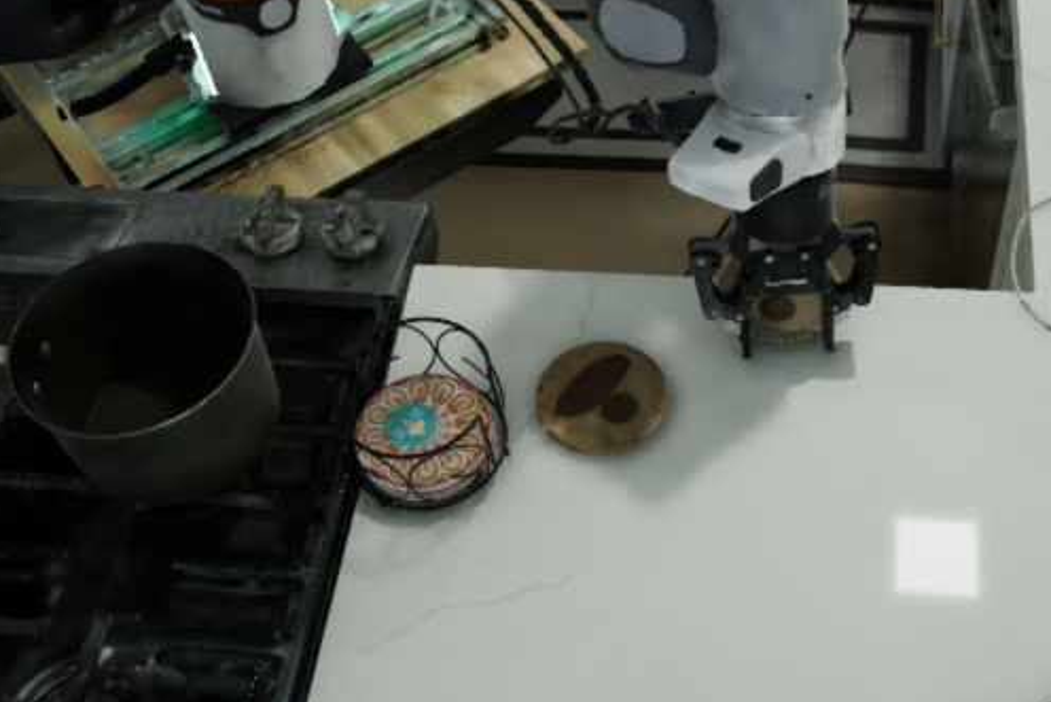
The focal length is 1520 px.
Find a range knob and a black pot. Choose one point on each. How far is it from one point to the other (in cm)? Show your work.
Range knob: at (268, 223), depth ≈ 124.2 cm
Black pot: at (145, 346), depth ≈ 115.9 cm
Gap in the image plane ≈ 12.4 cm
Depth gap = 124.2 − 115.9 = 8.3 cm
Distance = √(gap in the image plane² + depth gap²) = √(12.4² + 8.3²) = 14.9 cm
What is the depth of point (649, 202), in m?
2.495
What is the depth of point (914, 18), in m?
2.715
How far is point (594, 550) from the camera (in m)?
1.086
